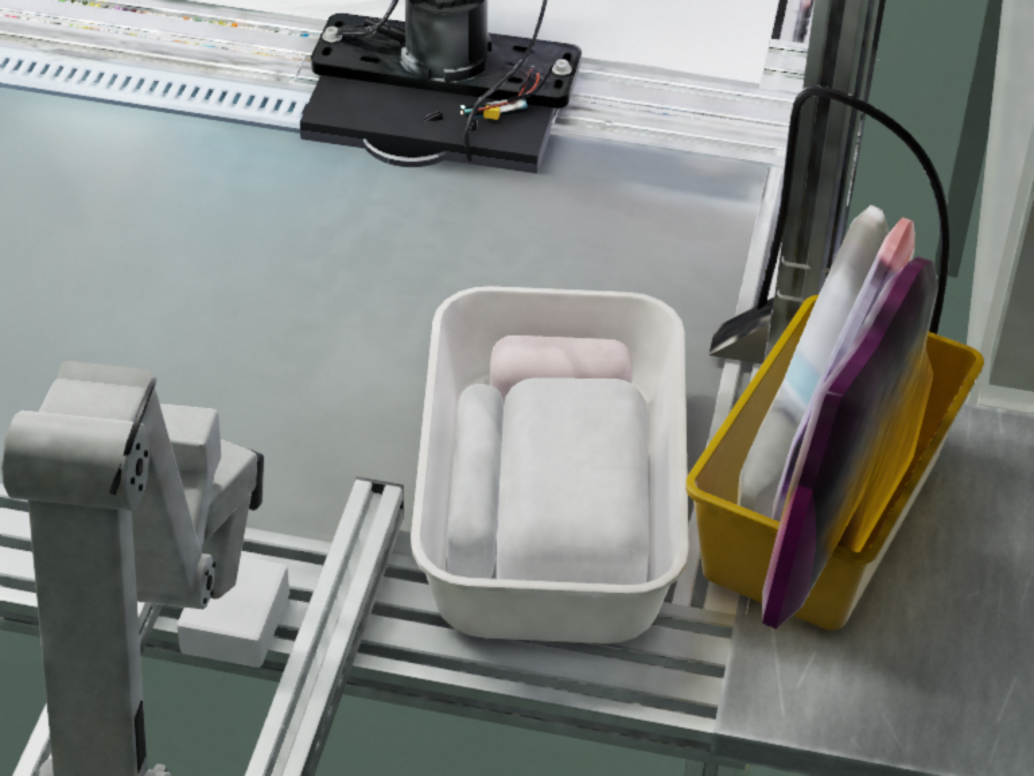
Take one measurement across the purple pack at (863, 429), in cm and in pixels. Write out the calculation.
Physical span ≈ 18.3 cm
Edges: (819, 576), (915, 258)
Span in the image = √((915 − 819)² + (576 − 258)²) = 332 px
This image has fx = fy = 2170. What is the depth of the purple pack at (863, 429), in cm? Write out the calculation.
Distance from the camera = focal length × physical span / span in the image = 2170 × 18.3 / 332 = 119.6 cm
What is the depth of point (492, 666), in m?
1.263
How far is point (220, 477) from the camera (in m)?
1.151
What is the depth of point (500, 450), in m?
1.319
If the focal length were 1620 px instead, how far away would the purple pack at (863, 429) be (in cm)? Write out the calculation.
Distance from the camera = focal length × physical span / span in the image = 1620 × 18.3 / 332 = 89.3 cm
